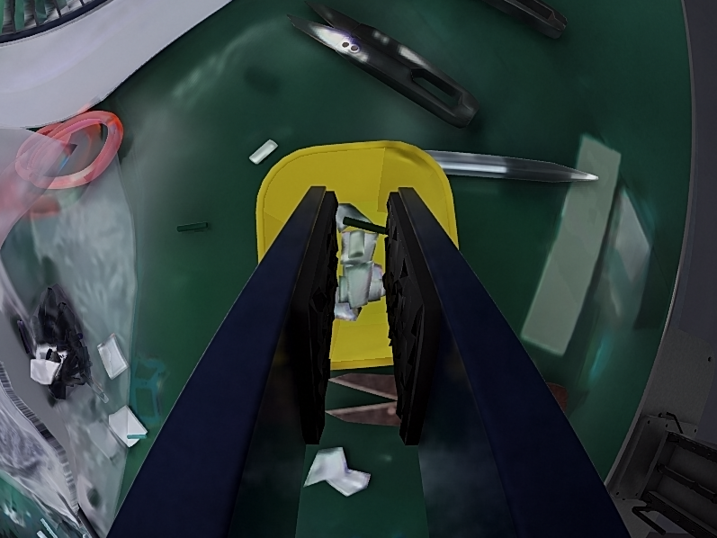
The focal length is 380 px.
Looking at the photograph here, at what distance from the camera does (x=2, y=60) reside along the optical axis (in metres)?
0.109

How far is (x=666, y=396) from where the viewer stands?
0.533 metres

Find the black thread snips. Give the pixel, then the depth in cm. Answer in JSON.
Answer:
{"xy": [396, 63], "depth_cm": 14.9}

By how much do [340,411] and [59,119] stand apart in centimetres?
20.3

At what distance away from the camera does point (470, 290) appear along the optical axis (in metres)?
0.043

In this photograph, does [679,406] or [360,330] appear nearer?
[360,330]

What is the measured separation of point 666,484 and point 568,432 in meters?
0.798

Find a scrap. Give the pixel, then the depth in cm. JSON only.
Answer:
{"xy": [360, 296], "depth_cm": 13.9}

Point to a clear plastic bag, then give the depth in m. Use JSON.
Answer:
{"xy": [32, 192], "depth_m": 0.104}

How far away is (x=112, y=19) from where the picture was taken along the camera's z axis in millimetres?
130

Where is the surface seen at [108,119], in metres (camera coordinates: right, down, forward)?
(-0.117, -0.069, 0.141)

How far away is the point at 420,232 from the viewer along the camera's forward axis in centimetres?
6.0

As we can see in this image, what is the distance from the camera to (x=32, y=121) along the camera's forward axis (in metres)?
0.133

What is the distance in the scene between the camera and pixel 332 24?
156 mm

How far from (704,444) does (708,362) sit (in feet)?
0.757

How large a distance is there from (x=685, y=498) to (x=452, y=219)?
2.433 ft

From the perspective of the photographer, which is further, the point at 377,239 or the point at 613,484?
the point at 613,484

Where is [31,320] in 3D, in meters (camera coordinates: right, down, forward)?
(-0.170, 0.028, 0.144)

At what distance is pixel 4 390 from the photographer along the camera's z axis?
11.0 cm

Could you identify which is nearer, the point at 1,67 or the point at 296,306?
the point at 296,306
